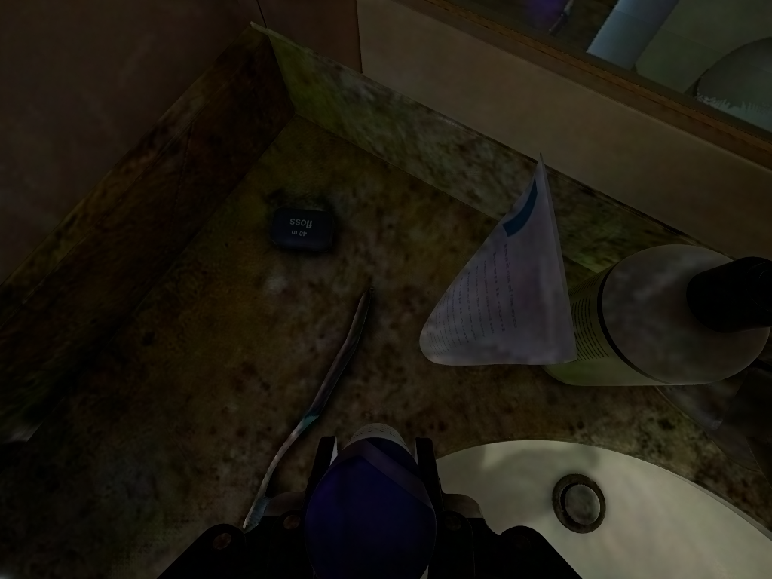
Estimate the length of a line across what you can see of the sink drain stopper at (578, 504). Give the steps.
Real size ≈ 3.7 cm
Edge pixels: (566, 511), (596, 495)
Apparent size = √((596 − 566)² + (511 − 495)²) = 34 px
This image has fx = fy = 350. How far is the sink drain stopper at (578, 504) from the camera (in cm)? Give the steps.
Depth = focal length × real size / apparent size = 350 × 3.7 / 34 = 38.1 cm
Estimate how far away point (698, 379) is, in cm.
15.3
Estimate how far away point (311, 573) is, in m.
0.091
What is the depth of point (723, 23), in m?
0.131
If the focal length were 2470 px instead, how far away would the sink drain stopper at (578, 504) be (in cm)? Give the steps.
Depth = focal length × real size / apparent size = 2470 × 3.7 / 34 = 268.8 cm
